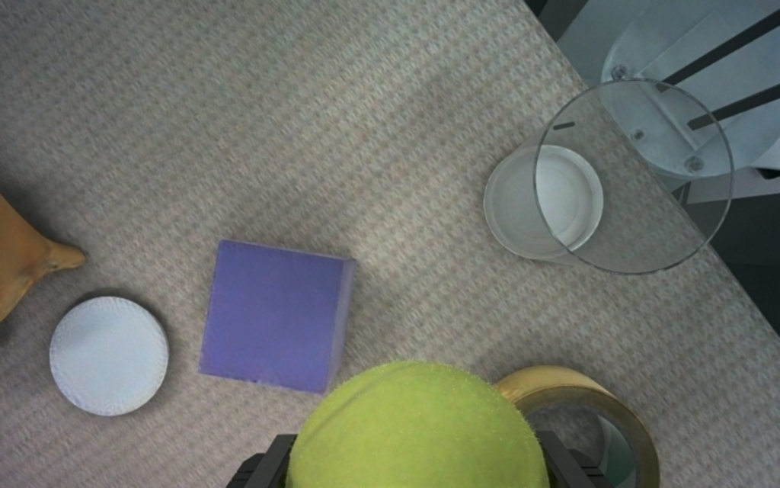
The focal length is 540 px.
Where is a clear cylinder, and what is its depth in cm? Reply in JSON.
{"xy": [656, 168], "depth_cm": 26.2}
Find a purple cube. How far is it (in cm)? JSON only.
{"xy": [303, 310], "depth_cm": 28.6}
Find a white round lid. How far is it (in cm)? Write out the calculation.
Position in the image: (115, 334)
Endpoints: (49, 356), (168, 356)
Span in pixels = 168 - 49 = 119 px
True span ≈ 7.8 cm
Distance = focal length × true span / span in pixels = 540 × 7.8 / 119 = 35.4 cm
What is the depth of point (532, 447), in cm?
12.2
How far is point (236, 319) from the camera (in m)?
0.287
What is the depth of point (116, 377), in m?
0.347
